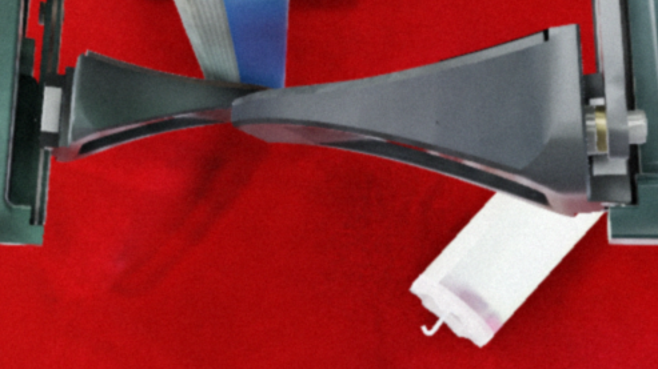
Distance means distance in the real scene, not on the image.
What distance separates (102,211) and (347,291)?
0.17m

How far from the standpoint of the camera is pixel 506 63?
10.1 cm

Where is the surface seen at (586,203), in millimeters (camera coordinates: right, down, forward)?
(42, 3, 111)

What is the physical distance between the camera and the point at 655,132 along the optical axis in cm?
11.4

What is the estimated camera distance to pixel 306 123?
12.5cm

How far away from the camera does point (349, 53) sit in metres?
0.41

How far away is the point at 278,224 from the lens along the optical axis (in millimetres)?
381

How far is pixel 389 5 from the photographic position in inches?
16.30

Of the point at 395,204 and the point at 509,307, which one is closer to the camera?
the point at 509,307

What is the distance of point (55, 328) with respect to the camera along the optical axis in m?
0.36

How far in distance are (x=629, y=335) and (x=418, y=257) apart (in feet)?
0.40

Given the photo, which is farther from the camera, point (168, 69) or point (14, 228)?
point (168, 69)

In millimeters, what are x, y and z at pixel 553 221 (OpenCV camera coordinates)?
(114, 20, 343)

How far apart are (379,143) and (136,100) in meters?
0.07

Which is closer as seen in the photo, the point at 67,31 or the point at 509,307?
the point at 509,307

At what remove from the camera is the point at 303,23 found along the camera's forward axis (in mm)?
409

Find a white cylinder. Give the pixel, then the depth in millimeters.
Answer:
(519,237), 340 millimeters

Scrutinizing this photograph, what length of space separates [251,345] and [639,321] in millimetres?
226
